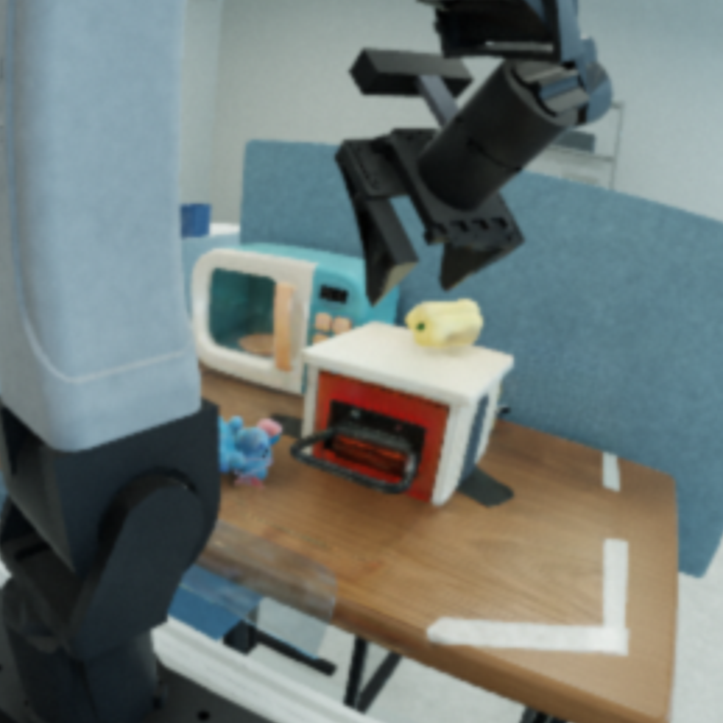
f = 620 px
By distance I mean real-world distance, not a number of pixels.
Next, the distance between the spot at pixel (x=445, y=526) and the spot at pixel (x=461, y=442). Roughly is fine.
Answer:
7 centimetres
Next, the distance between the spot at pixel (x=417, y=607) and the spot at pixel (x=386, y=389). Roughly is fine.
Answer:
18 centimetres
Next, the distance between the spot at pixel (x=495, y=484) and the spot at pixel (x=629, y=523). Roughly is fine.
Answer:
13 centimetres
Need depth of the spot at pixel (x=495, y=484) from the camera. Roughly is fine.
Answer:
54 centimetres
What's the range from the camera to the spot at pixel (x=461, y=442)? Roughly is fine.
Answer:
49 centimetres
